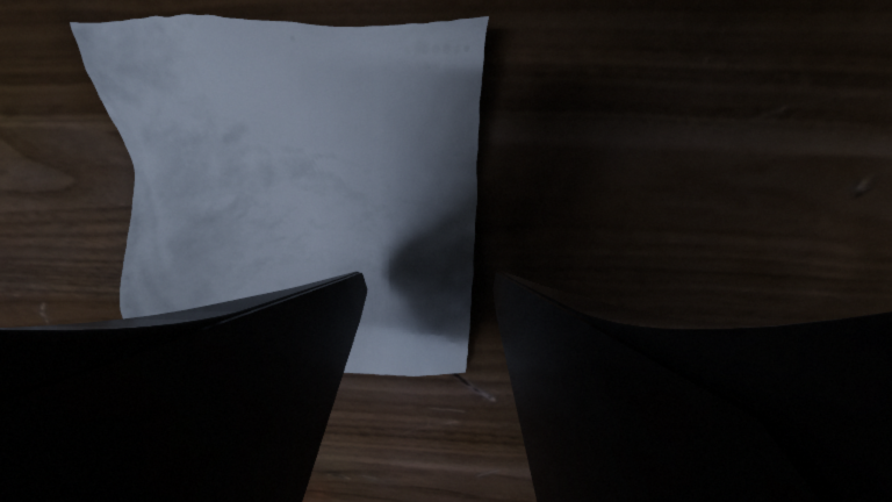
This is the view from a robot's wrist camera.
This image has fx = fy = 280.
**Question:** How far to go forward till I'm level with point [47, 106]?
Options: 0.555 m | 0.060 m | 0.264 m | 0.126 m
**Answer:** 0.060 m

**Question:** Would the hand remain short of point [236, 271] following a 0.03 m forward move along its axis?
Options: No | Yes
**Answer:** No

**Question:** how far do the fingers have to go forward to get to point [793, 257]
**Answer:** 0.012 m.

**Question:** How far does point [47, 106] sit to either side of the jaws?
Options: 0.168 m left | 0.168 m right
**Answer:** 0.168 m left

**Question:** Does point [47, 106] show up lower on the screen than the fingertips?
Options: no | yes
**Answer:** no

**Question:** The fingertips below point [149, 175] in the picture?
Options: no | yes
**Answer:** yes

